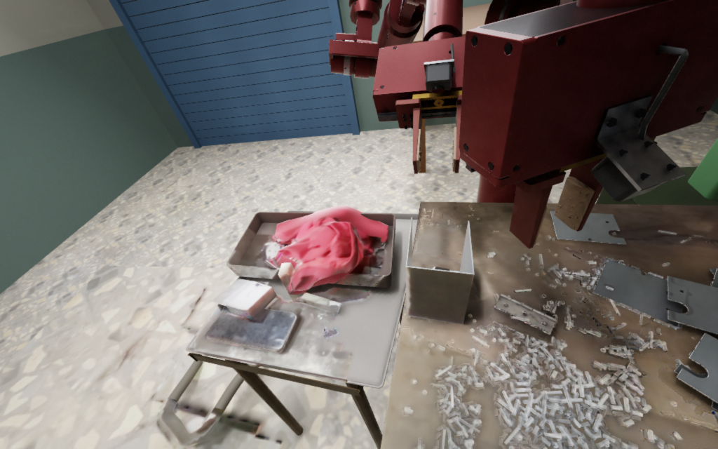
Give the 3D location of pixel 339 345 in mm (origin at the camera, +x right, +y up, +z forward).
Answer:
(-33, -210, 512)

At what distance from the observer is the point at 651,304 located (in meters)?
0.314

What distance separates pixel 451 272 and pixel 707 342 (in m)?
0.240

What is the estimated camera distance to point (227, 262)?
61.8 cm

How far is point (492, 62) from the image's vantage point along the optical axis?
140 millimetres

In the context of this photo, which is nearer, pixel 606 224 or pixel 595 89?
pixel 595 89

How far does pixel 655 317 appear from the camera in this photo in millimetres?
303

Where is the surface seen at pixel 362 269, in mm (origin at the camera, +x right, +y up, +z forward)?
(6, -90, 586)

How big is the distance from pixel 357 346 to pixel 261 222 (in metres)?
0.406

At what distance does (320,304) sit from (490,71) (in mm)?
496

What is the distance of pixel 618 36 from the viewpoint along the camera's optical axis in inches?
5.12

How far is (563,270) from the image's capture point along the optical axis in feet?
1.176

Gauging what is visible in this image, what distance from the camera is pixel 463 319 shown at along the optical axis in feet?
1.068

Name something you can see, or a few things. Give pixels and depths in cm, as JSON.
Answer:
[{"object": "red cloth", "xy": [331, 244], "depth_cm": 50.4}, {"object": "brown-grey tray", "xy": [262, 226], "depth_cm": 74.2}, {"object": "silver hinge", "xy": [530, 315], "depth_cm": 32.4}]

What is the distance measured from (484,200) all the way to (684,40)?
682 millimetres

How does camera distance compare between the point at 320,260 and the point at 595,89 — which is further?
the point at 320,260

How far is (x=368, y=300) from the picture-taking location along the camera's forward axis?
22.42 inches
